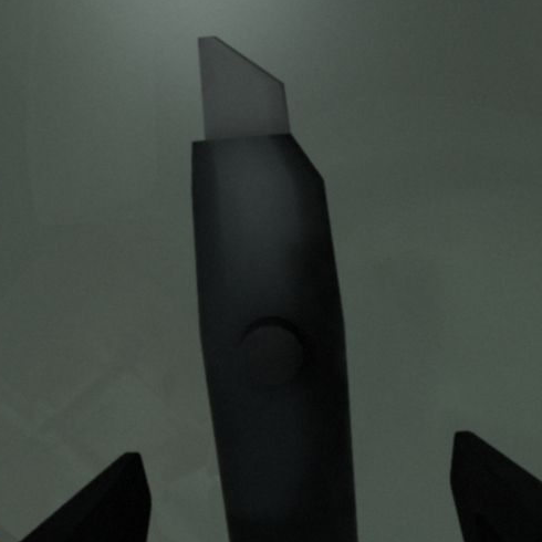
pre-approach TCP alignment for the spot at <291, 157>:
left by 0.1 cm, then up by 5.9 cm
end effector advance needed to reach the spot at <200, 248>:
0.6 cm
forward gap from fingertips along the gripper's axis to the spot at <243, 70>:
1.6 cm
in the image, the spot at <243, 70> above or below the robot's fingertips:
above
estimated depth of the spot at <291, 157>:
8.8 cm
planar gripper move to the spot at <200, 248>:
left by 1.7 cm, then up by 4.4 cm
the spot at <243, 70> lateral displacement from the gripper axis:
left by 0.8 cm
